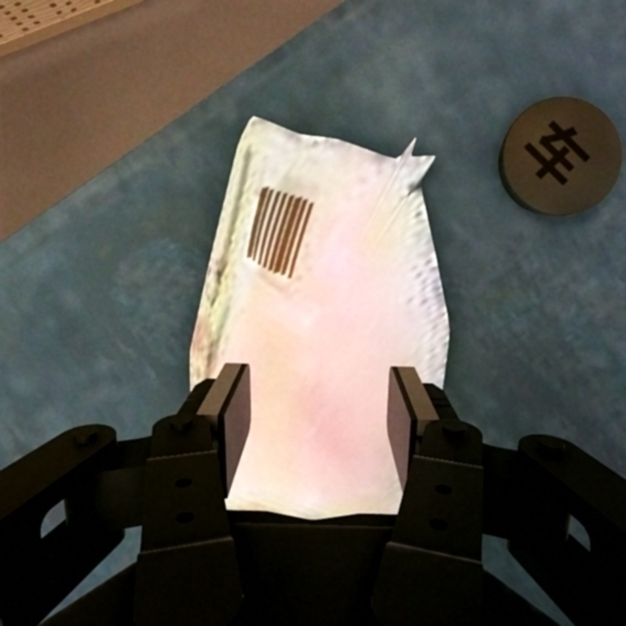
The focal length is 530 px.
Tell me which of the dark round disc near (x=572, y=168) and pixel (x=517, y=461) is more distant from the lens. Answer in a sentence.
=> Seen from the camera, of the dark round disc near (x=572, y=168) and pixel (x=517, y=461) the further one is the dark round disc near (x=572, y=168).
Let me know the depth of pixel (x=246, y=52). (Unit: cm) Tell me briefly.
=> The camera depth at pixel (x=246, y=52) is 99.4 cm.
What is the true 3D distance from pixel (x=308, y=227) to the dark round disc near (x=572, y=168) in cm? Answer in a sentence.
=> Pixel (x=308, y=227) and the dark round disc near (x=572, y=168) are 12.0 cm apart.
Estimate the true distance between pixel (x=112, y=619) and pixel (x=246, y=52). (Unit: cm) Answer in a sentence.
=> A straight line from pixel (x=112, y=619) to pixel (x=246, y=52) would be 106.9 cm long.
Of pixel (x=271, y=144) and pixel (x=201, y=384), which one is farther from the camera? Answer in a sentence.
=> From the camera's viewpoint, the farther of pixel (x=201, y=384) and pixel (x=271, y=144) is pixel (x=271, y=144).
depth from camera for pixel (x=112, y=619)
(Unit: cm) Tell me briefly.
=> The camera is separated from pixel (x=112, y=619) by 6.7 cm.
how far between pixel (x=254, y=338) and pixel (x=201, y=384)
(Unit: cm) Tell me briefly.
=> The distance separating pixel (x=254, y=338) and pixel (x=201, y=384) is roughly 7.7 cm.
